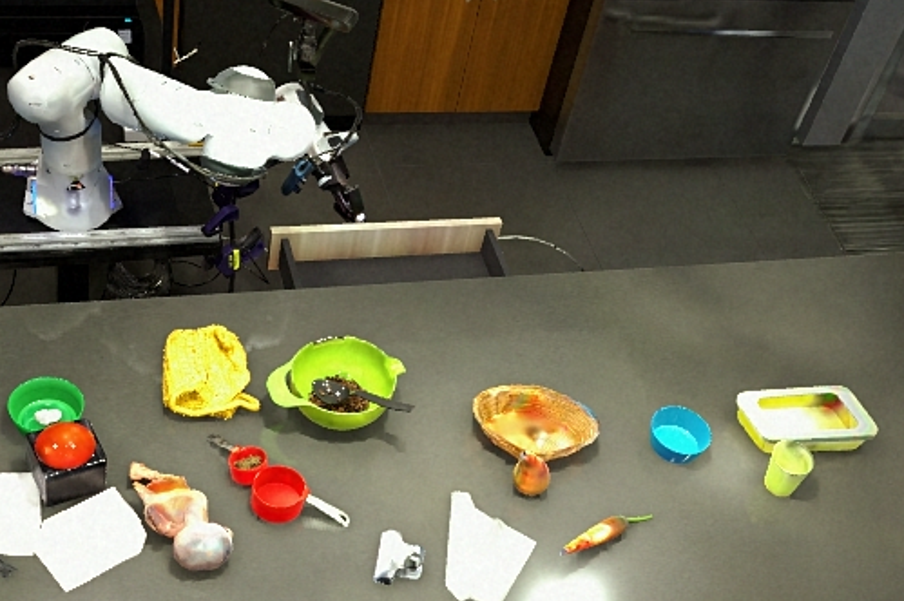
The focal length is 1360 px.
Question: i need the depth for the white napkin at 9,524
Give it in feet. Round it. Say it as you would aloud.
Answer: Seven feet.

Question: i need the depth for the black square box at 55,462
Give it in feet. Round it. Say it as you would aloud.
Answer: Seven feet.

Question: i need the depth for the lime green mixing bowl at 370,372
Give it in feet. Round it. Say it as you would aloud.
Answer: Eight feet.

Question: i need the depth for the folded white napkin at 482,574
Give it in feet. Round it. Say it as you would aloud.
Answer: Eight feet.

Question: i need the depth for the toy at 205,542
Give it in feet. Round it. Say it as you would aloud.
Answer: Seven feet.

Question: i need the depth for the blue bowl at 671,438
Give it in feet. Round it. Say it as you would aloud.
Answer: Nine feet.

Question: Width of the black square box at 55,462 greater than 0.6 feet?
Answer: No.

